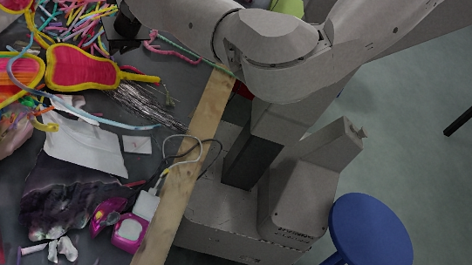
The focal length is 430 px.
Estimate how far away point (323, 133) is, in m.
1.472
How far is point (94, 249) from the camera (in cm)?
75.3
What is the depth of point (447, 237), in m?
2.256
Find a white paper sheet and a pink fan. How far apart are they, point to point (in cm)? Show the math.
White paper sheet: pixel (64, 143), depth ≈ 76.9 cm
Pink fan: pixel (59, 73), depth ≈ 94.2 cm
Difference across the image ≈ 16.2 cm
Depth difference = 94.2 - 76.9 = 17.3 cm
Total distance = √(difference across the image² + depth difference²) = √(16.2² + 17.3²) = 23.7 cm
